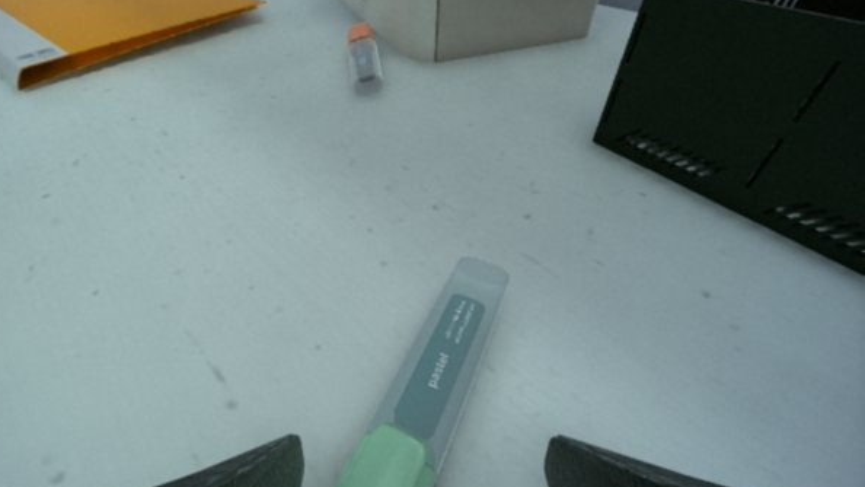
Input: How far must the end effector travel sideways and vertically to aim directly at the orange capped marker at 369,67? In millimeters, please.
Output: 28 left / 62 up
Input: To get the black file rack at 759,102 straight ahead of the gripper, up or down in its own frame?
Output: up
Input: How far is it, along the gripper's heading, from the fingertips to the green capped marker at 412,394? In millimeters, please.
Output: 26
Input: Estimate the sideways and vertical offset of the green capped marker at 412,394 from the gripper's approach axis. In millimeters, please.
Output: 1 left / 19 down
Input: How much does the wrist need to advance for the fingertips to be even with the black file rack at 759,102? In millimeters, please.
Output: 126
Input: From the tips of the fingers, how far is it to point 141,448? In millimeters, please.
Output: 100
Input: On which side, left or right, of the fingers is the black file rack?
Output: right
